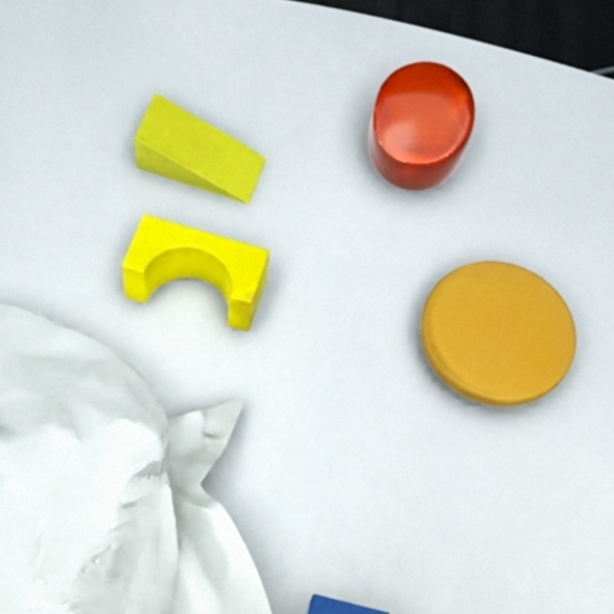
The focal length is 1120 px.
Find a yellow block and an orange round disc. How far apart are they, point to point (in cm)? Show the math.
Yellow block: pixel (160, 143), depth: about 54.1 cm
Orange round disc: pixel (487, 336), depth: about 51.6 cm
Offset across the image: about 18.0 cm
Depth offset = 54.1 - 51.6 = 2.5 cm
Straight-line distance = sqrt(offset across the image^2 + depth offset^2) = sqrt(18.0^2 + 2.5^2) = 18.2 cm
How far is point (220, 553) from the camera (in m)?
0.433
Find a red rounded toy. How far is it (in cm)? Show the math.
Location: (419, 157)
Opposite edges: (408, 190), (434, 62)
Span in the image = sqrt((434 - 408)^2 + (190 - 62)^2) = 131 px
Real span: about 6.3 cm
Distance = focal length * real span / span in the image = 1120 * 6.3 / 131 = 53.9 cm
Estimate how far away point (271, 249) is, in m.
0.548
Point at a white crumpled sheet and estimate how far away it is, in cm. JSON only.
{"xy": [238, 613], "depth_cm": 43.1}
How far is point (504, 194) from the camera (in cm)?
57.7
